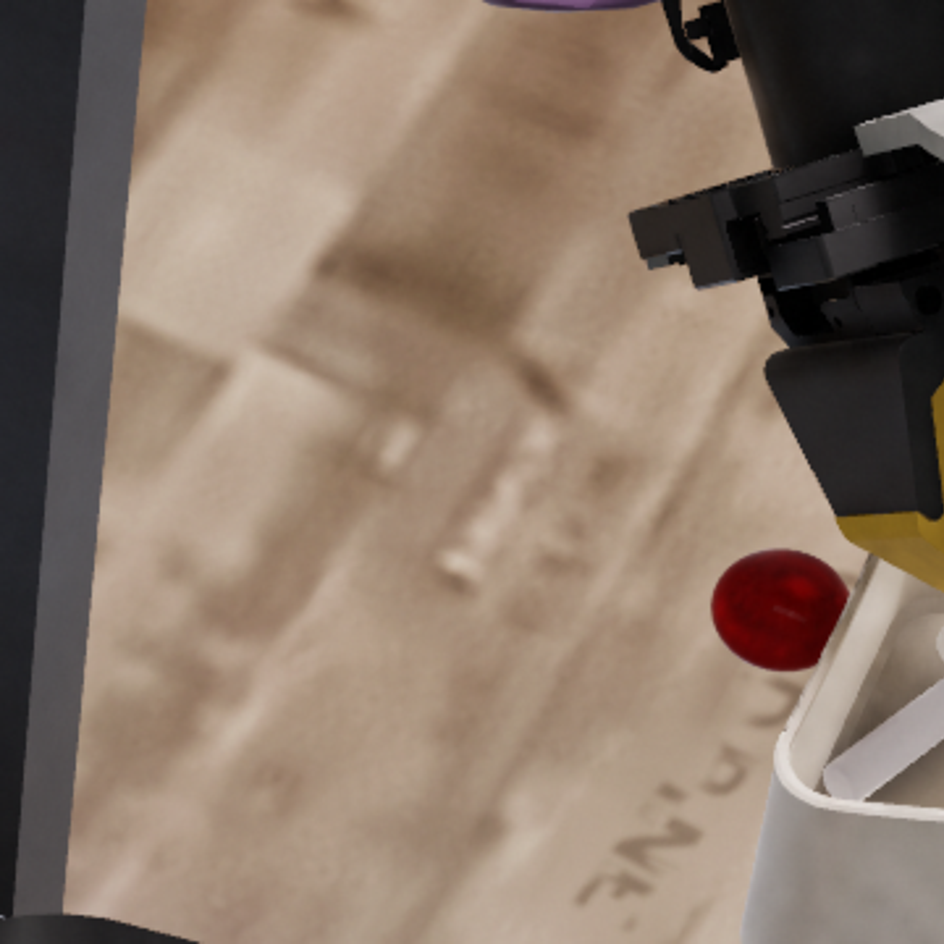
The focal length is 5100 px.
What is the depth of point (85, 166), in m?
1.409
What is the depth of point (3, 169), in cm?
140.8
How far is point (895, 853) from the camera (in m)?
0.997
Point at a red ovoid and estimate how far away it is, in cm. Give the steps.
Location: (764, 614)
Edges: (746, 663), (802, 552)
Apparent span = sqrt((802 - 746)^2 + (663 - 552)^2) = 124 px
Real span: about 2.7 cm
Depth = focal length * real span / apparent span = 5100 * 2.7 / 124 = 111.0 cm
